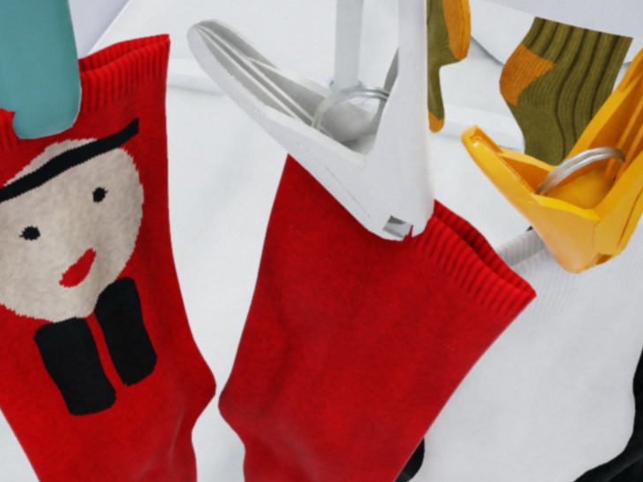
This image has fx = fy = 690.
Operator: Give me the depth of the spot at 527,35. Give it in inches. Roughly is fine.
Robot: 17
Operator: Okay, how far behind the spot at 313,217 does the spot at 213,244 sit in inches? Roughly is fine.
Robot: 16
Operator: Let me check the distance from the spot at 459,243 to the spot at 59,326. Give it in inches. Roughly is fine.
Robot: 5
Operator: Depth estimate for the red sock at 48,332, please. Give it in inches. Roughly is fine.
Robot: 7
